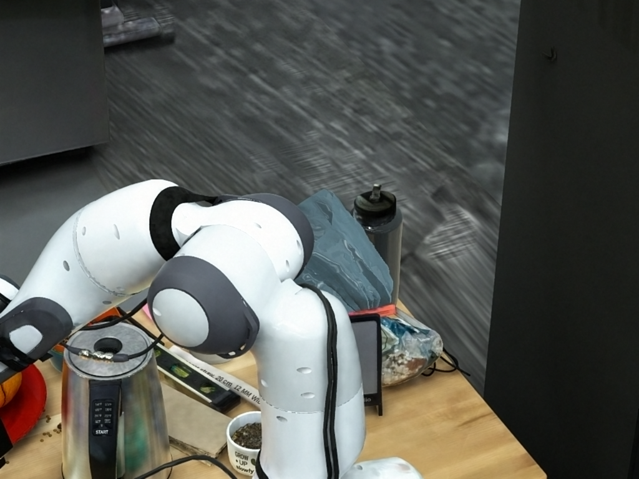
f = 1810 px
Q: In the actual world, pixel (521, 270) is how far from pixel (548, 278)? I need it in feet.
A: 0.3 feet
Q: What's nearer the camera in this picture, pixel (194, 337) or pixel (613, 43)?
A: Pixel (194, 337)
Q: Pixel (196, 332) and pixel (521, 270): which one is nearer to the camera?
A: Pixel (196, 332)
Q: From where this photo was taken, how far away is pixel (550, 275)? I need it in feet.
A: 11.2 feet
